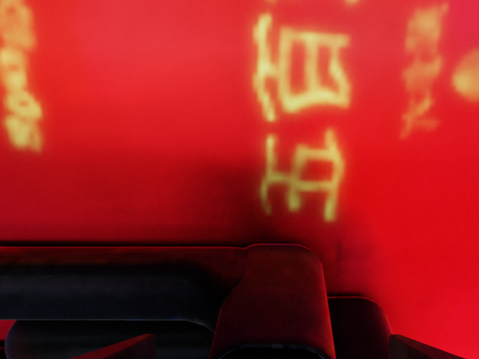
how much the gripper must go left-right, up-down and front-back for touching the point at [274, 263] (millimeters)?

0 mm to the right, then 19 mm up, then 20 mm forward

